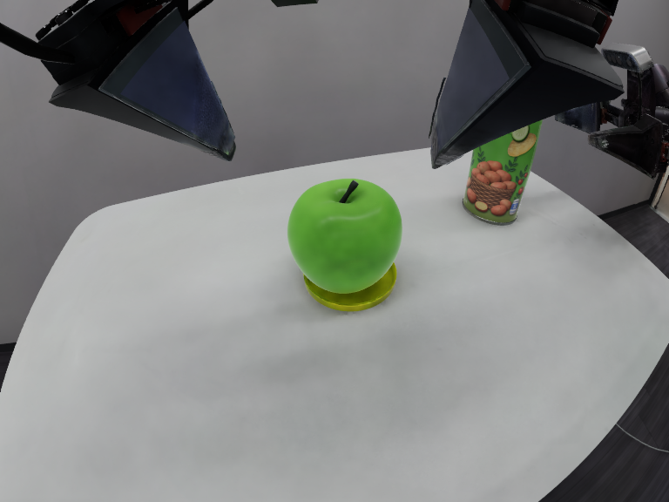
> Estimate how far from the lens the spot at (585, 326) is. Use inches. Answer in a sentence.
The camera sees the spot at (585, 326) at a depth of 6.8 inches.
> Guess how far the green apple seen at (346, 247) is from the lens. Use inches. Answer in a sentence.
The range from the camera to the green apple seen at (346, 247) is 6.7 inches.
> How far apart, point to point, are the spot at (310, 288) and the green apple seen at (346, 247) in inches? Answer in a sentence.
The vector from the spot at (310, 288) to the green apple seen at (346, 247) has a length of 2.3 inches.
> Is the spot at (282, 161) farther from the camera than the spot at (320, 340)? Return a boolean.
True
